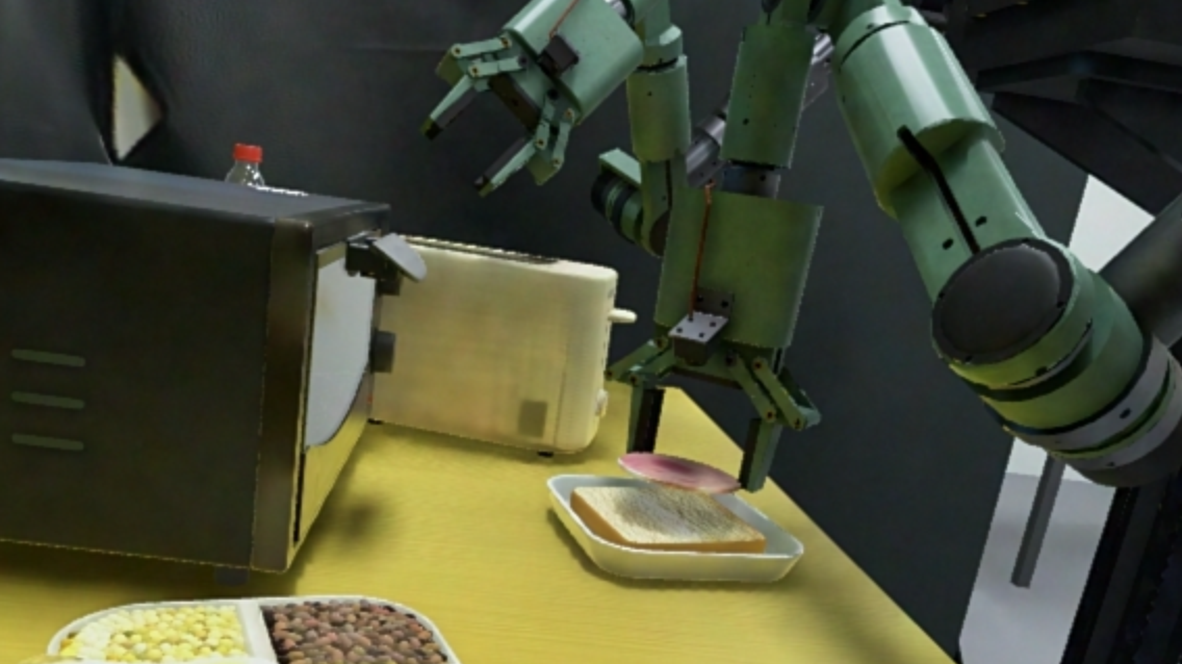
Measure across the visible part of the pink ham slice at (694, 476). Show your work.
Physical size ≈ 8.5 cm
Endpoints: (618, 461), (740, 485)
Size in pixels = √((740 - 618)² + (485 - 461)²) = 124 px
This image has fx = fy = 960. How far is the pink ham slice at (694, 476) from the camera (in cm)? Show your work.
Distance = focal length · physical size / size in pixels = 960 · 8.5 / 124 = 65.8 cm
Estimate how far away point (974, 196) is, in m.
0.448
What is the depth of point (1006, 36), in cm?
77.0
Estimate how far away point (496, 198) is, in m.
1.347
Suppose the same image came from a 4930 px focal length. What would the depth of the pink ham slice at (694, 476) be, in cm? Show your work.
Distance = focal length · physical size / size in pixels = 4930 · 8.5 / 124 = 337.9 cm
